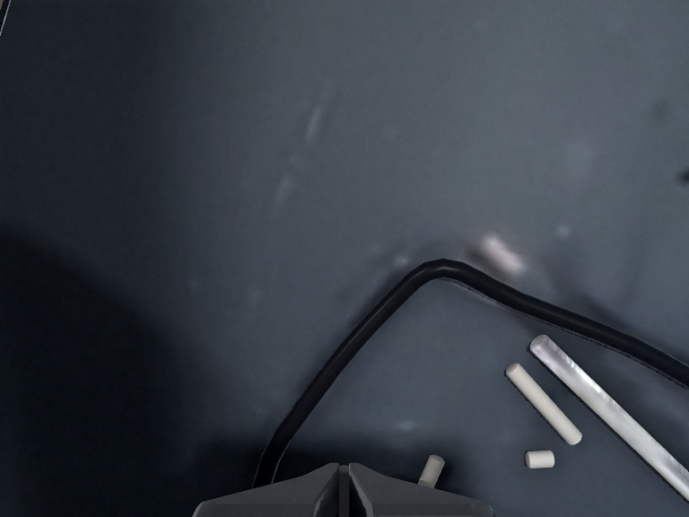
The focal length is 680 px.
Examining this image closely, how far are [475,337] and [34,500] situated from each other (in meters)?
0.133

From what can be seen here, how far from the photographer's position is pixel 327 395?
0.188m

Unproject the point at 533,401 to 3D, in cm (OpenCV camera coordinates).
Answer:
(5.1, 3.9, 18.4)

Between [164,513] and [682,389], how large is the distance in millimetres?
150

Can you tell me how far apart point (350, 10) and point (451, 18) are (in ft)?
0.084

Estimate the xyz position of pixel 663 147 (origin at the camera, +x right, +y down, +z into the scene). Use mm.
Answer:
(83, -29, 176)

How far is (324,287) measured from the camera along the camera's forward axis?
183 millimetres

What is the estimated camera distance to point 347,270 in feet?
0.598

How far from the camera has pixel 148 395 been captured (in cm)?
18.8

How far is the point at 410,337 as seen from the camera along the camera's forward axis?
18.5 cm

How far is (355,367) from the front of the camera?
18.7cm

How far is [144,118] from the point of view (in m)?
0.175

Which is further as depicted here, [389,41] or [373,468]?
[373,468]

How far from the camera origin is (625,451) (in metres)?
0.191

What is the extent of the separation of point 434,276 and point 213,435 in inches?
3.02

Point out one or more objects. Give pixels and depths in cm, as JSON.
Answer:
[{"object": "black glue gun cord", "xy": [490, 291], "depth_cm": 17.8}, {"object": "off-white stick", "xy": [435, 467], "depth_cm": 18.7}, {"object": "long stick", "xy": [545, 354], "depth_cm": 18.0}]
